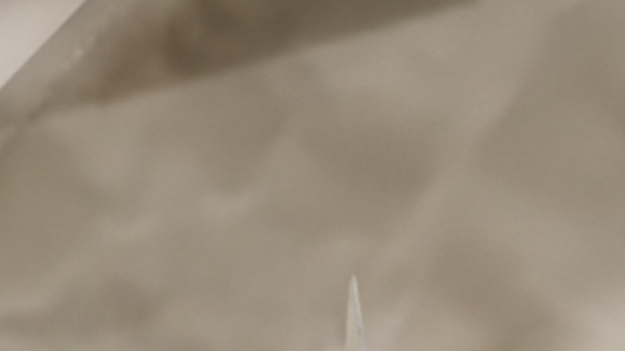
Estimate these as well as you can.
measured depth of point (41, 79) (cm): 22
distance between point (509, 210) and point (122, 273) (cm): 7
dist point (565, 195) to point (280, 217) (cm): 5
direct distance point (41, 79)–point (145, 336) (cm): 5
